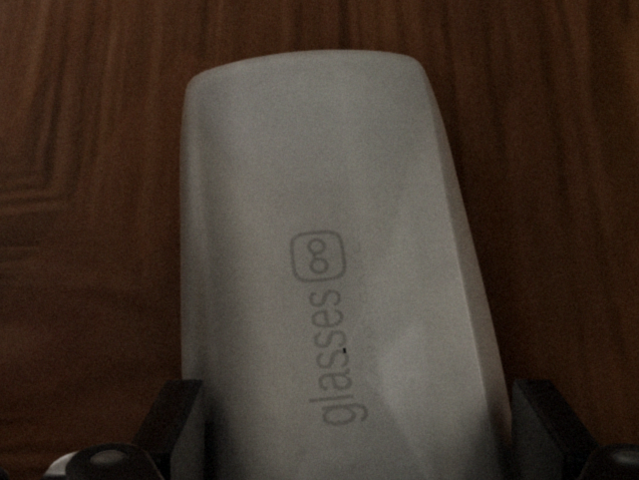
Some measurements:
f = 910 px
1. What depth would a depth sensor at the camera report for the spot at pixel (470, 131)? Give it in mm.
Approximately 236mm
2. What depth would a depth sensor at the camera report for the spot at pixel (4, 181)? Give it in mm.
Approximately 320mm
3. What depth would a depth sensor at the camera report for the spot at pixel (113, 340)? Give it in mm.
Approximately 266mm
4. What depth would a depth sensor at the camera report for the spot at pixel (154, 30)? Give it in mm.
Approximately 314mm
